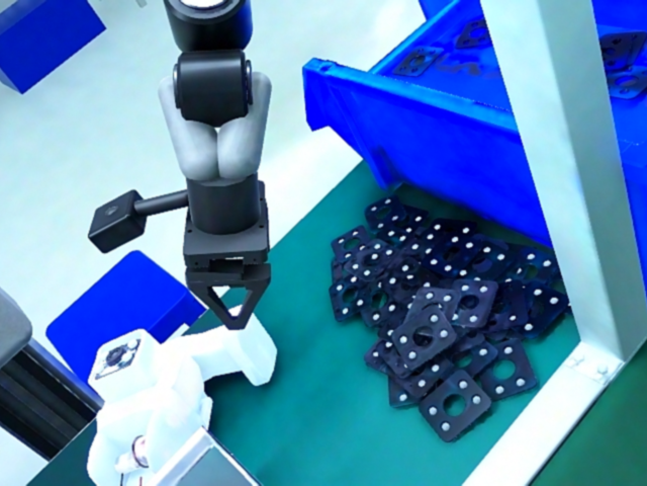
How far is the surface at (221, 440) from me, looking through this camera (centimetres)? 70.9
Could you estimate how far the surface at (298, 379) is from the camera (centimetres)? 72.3
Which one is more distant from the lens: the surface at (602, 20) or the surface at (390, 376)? surface at (602, 20)
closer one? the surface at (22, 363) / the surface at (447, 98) surface at (447, 98)
